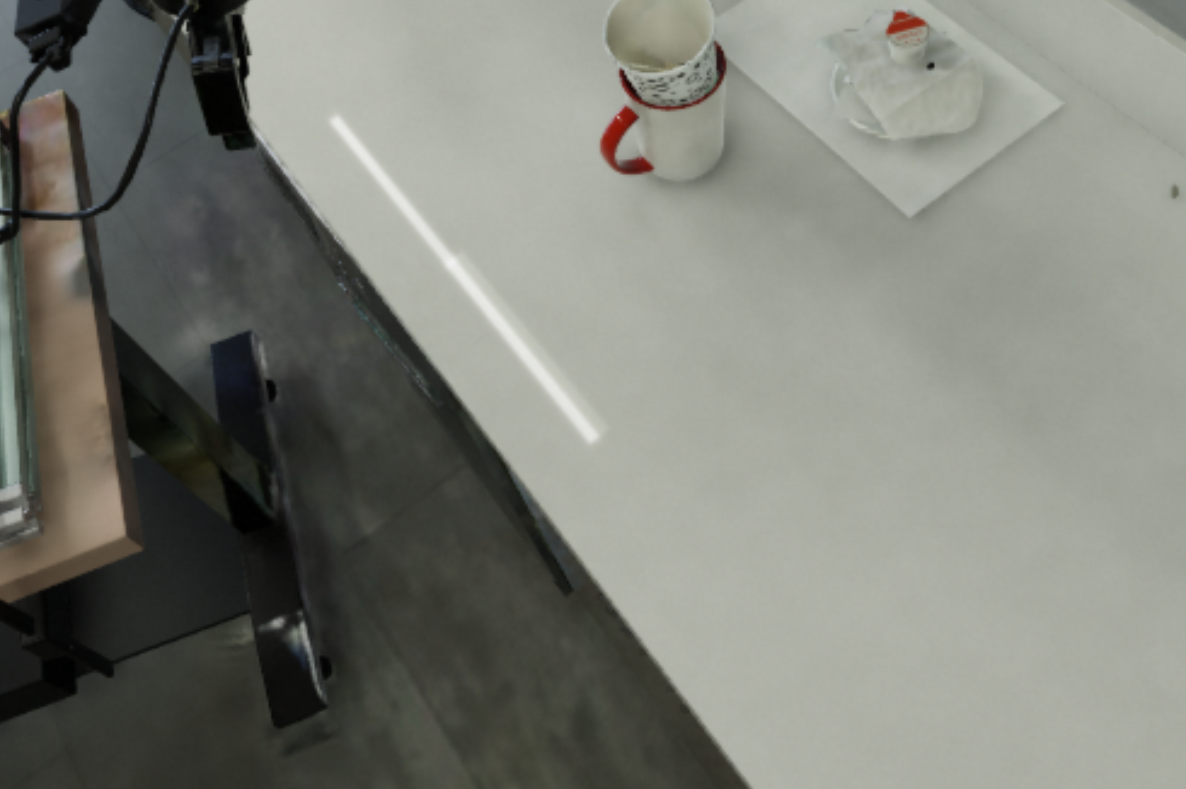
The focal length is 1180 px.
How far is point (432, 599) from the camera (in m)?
1.756
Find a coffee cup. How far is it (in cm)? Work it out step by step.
Position in the image: (676, 10)
Edge pixels: (605, 42), (713, 42)
Apparent size = 713 − 605 = 108 px
Actual size ≈ 8.7 cm
Depth = focal length × actual size ÷ apparent size = 1180 × 8.7 ÷ 108 = 95.1 cm
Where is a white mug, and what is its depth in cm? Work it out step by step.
Position in the image: (678, 153)
Edge pixels: (622, 107), (723, 112)
Apparent size = √((723 − 622)² + (112 − 107)²) = 101 px
Actual size ≈ 8.5 cm
Depth = focal length × actual size ÷ apparent size = 1180 × 8.5 ÷ 101 = 99.3 cm
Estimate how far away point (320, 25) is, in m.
1.218
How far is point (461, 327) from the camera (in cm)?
100.0
